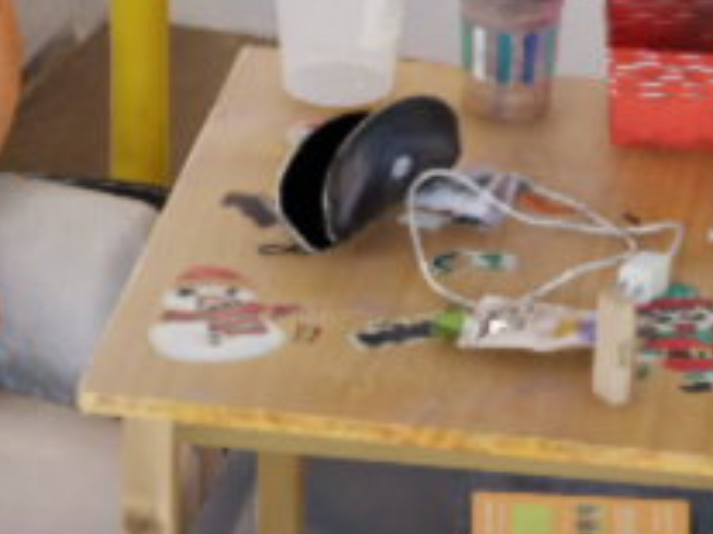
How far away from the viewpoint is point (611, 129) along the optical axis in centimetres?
316.5

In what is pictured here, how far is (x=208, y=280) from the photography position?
9.664 feet

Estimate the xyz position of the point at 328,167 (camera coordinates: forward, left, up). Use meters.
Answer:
(2.958, 0.020, 0.071)

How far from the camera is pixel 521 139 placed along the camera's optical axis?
10.431 ft

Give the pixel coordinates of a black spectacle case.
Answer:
(318, 184)

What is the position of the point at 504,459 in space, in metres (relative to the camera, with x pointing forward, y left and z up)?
(2.825, -0.101, -0.131)

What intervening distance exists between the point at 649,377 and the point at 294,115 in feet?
1.61

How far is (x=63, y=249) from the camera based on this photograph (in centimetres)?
399.2

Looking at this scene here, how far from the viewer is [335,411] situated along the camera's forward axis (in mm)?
2774

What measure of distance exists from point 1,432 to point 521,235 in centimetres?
103.0

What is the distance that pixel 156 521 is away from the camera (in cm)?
286.4

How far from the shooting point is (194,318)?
2892mm

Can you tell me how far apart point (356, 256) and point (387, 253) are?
0.02 metres

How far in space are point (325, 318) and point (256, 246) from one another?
124 mm

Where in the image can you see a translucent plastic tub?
(328, 1)

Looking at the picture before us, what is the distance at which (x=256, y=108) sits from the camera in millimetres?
3218
